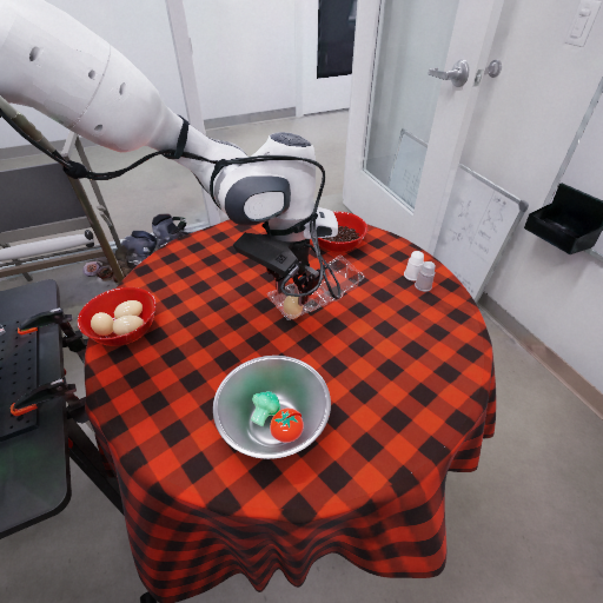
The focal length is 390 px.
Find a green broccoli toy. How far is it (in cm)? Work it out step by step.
Pixel: (266, 408)
Endpoints: (255, 408), (280, 409)
Size in pixels = sqrt((280 - 255)^2 + (409 - 408)^2) = 25 px
True size ≈ 4.5 cm
Depth = focal length * true size / size in pixels = 390 * 4.5 / 25 = 70.2 cm
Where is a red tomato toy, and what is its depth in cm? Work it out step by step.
Pixel: (287, 425)
Endpoints: (274, 438), (298, 413)
Size in pixels = sqrt((298 - 274)^2 + (438 - 413)^2) = 35 px
True size ≈ 5.9 cm
Depth = focal length * true size / size in pixels = 390 * 5.9 / 35 = 65.7 cm
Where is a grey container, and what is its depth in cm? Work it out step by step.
Pixel: (428, 275)
Endpoints: (422, 290), (428, 261)
Size in pixels = sqrt((428 - 422)^2 + (290 - 261)^2) = 30 px
True size ≈ 7.6 cm
Depth = focal length * true size / size in pixels = 390 * 7.6 / 30 = 98.8 cm
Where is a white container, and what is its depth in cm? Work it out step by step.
Pixel: (415, 264)
Endpoints: (408, 279), (420, 252)
Size in pixels = sqrt((420 - 408)^2 + (279 - 252)^2) = 30 px
True size ≈ 7.7 cm
Depth = focal length * true size / size in pixels = 390 * 7.7 / 30 = 100.1 cm
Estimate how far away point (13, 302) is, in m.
0.934
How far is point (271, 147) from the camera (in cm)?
62.0
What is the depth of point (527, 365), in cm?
173.3
